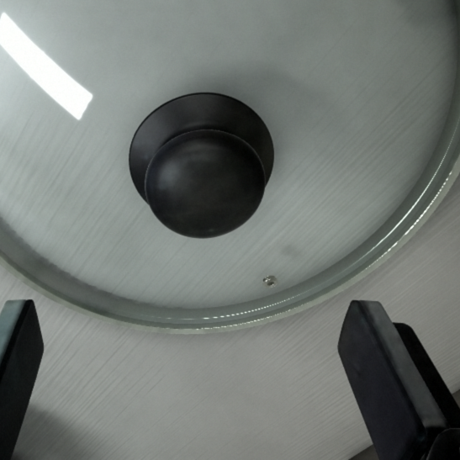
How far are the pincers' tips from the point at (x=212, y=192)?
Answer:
4.1 centimetres.
